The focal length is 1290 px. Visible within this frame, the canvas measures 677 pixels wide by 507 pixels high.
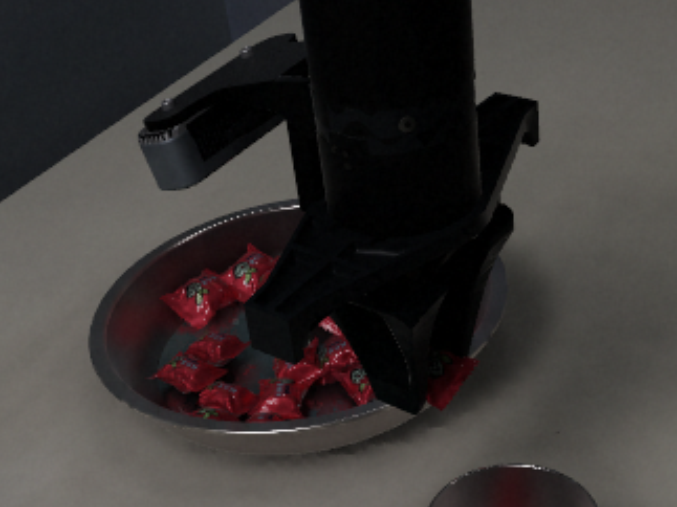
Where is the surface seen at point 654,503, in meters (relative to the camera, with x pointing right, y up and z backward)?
(0.143, -0.114, -0.593)

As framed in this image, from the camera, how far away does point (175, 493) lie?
0.64 m

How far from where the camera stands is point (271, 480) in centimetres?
64.1

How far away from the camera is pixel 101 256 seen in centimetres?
86.1

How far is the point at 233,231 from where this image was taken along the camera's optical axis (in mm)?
804

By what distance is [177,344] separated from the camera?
0.75 m

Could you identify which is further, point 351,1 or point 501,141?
point 501,141

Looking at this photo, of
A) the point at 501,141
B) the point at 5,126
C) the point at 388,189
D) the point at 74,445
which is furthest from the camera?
the point at 5,126

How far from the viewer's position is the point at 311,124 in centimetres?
46.2

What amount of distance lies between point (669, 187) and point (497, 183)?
384 millimetres

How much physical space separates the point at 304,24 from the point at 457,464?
0.28 metres

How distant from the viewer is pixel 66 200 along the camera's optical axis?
3.087 feet

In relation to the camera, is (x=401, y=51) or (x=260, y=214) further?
(x=260, y=214)

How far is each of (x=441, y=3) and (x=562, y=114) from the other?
0.55 m

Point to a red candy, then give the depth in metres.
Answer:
[445,384], 0.520 metres

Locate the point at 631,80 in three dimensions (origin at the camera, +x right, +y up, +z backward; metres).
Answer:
(0.216, 0.127, -0.975)

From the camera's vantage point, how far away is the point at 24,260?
2.857 ft

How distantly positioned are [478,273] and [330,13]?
0.13 metres
